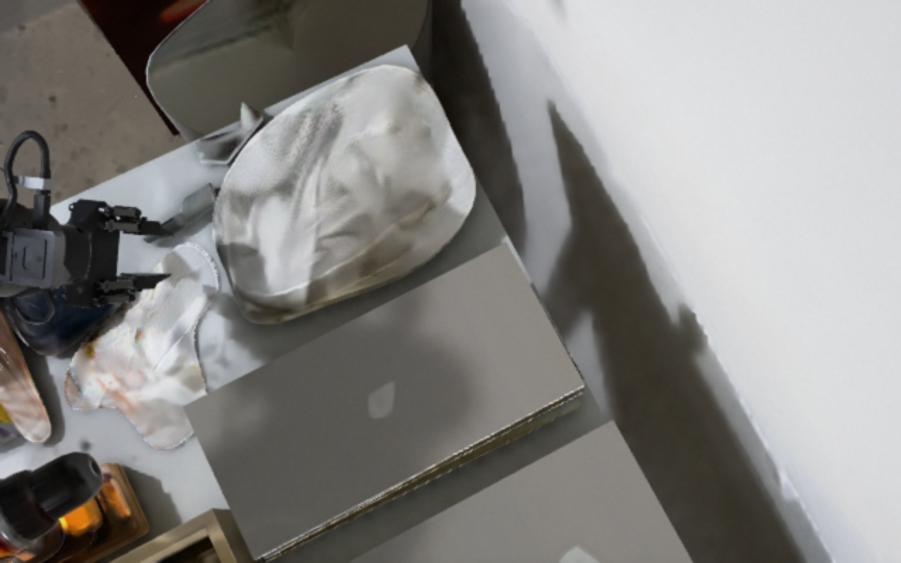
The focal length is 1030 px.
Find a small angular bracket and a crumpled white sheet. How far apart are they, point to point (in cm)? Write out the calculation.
Small angular bracket: pixel (211, 147), depth ≈ 103.8 cm
Crumpled white sheet: pixel (149, 384), depth ≈ 99.1 cm
Difference across the image ≈ 24.0 cm
Depth difference = 103.8 - 99.1 = 4.7 cm
Straight-line distance = sqrt(difference across the image^2 + depth difference^2) = sqrt(24.0^2 + 4.7^2) = 24.5 cm
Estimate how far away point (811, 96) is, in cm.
64.1
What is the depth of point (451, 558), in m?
0.87
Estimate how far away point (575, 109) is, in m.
1.12
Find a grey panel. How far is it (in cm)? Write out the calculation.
Pixel: (363, 410)
Edges: (218, 483), (547, 315)
Apparent span = sqrt((547 - 218)^2 + (483 - 315)^2) = 369 px
Actual span ≈ 32.3 cm
Distance from the camera = focal length * actual span / apparent span = 1030 * 32.3 / 369 = 90.2 cm
